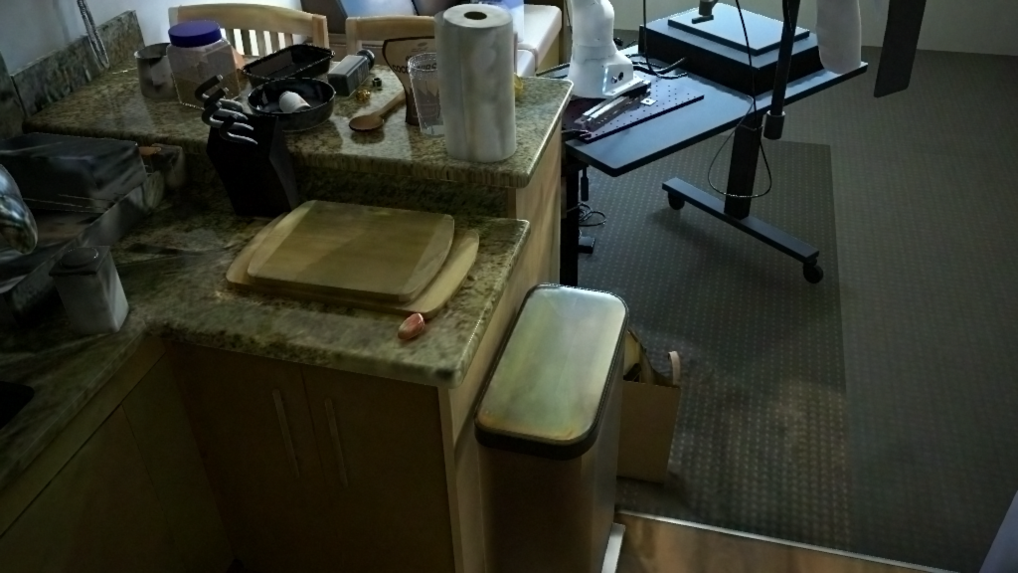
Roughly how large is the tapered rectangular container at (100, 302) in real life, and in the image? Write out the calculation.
Real span ≈ 15.6 cm
Edge pixels: (76, 247), (101, 334)
Apparent span = √((101 - 76)² + (334 - 247)²) = 91 px
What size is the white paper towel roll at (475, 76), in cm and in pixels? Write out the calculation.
Real span ≈ 30.6 cm
Edge pixels: (472, 4), (480, 161)
Apparent span = √((480 - 472)² + (161 - 4)²) = 157 px
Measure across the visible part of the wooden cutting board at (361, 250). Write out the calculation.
Real span ≈ 36.8 cm
Edge pixels: (263, 240), (445, 260)
Apparent span = √((445 - 263)² + (260 - 240)²) = 183 px
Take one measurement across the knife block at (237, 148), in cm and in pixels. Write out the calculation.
Real span ≈ 15.2 cm
Edge pixels: (209, 158), (283, 133)
Apparent span = √((283 - 209)² + (158 - 133)²) = 78 px
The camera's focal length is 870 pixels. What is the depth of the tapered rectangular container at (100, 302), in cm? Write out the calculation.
Depth = focal length · real span / apparent span = 870 · 15.6 / 91 = 149.1 cm
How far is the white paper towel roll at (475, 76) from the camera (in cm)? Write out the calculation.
Depth = focal length · real span / apparent span = 870 · 30.6 / 157 = 169.6 cm
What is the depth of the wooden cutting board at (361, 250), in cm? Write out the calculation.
Depth = focal length · real span / apparent span = 870 · 36.8 / 183 = 175.0 cm
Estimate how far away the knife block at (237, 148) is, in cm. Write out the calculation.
Depth = focal length · real span / apparent span = 870 · 15.2 / 78 = 169.5 cm
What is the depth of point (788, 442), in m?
2.449
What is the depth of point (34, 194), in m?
1.836
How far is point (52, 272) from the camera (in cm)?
146.0
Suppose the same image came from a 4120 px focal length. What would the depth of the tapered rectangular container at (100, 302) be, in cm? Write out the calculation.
Depth = focal length · real span / apparent span = 4120 · 15.6 / 91 = 706.3 cm
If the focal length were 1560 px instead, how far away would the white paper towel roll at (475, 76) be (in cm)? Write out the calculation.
Depth = focal length · real span / apparent span = 1560 · 30.6 / 157 = 304.1 cm
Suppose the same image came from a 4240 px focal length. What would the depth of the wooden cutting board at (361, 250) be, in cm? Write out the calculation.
Depth = focal length · real span / apparent span = 4240 · 36.8 / 183 = 852.6 cm
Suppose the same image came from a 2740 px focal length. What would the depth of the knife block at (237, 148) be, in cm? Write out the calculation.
Depth = focal length · real span / apparent span = 2740 · 15.2 / 78 = 533.9 cm
